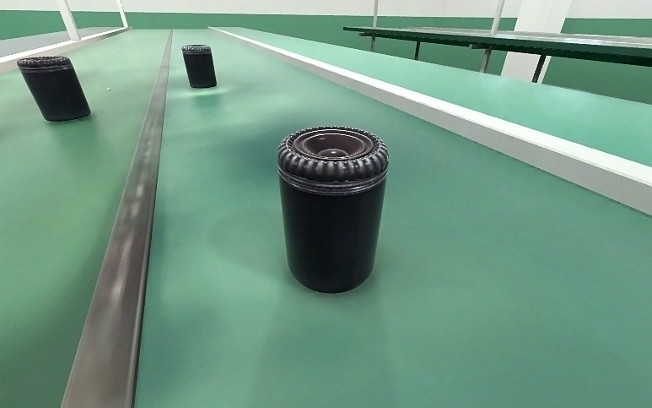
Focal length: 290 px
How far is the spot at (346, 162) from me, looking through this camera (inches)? Approx. 5.3in
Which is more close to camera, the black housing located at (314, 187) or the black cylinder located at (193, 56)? The black housing
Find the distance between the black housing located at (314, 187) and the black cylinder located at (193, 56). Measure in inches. Approx. 25.0in
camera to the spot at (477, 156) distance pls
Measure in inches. Approx. 13.8in
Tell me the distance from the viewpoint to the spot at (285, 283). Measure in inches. Approx. 7.4in
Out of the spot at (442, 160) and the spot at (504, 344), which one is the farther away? The spot at (442, 160)
